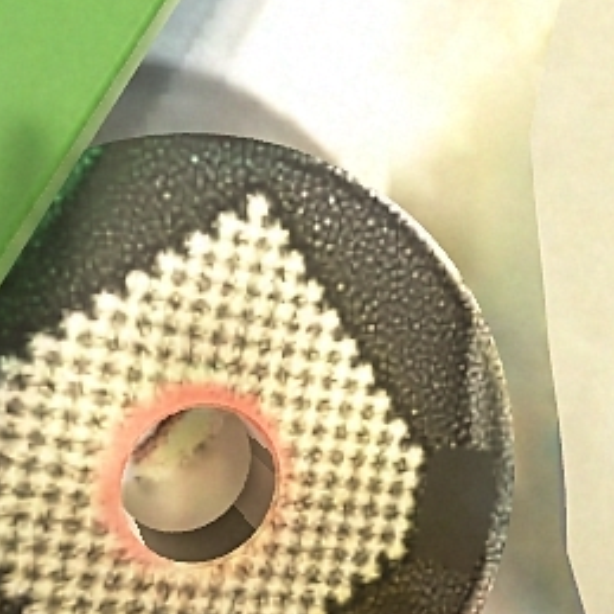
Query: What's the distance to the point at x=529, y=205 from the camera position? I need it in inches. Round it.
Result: About 11 in.
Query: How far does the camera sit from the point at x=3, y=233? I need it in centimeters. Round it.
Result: About 17 cm from the camera.
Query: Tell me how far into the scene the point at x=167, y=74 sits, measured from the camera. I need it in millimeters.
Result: It's 239 mm away.
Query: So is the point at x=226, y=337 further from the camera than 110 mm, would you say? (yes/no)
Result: yes
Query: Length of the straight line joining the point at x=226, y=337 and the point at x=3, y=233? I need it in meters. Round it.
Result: The distance is about 0.06 m.
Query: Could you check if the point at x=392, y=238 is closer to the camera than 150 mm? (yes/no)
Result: no
